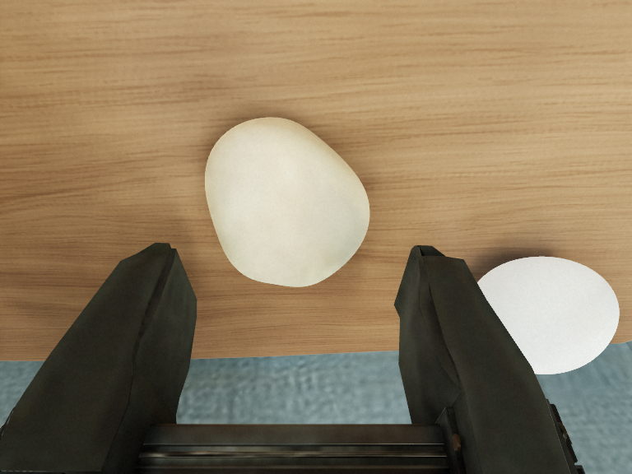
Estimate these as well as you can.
<question>Is the beige potato at (304, 216) more distant from the camera than 5 cm?
(A) No (B) Yes</question>
<answer>(B) Yes</answer>
<question>delta depth the surface at (288, 113) vs the surface at (110, 280)?
(A) 12.8 cm (B) 7.5 cm (C) 2.6 cm (D) 4.4 cm</question>
<answer>(C) 2.6 cm</answer>
<question>Estimate the distance between the camera and the surface at (613, 110).
(A) 10.5 cm (B) 5.4 cm (C) 2.7 cm (D) 20.8 cm</question>
<answer>(A) 10.5 cm</answer>
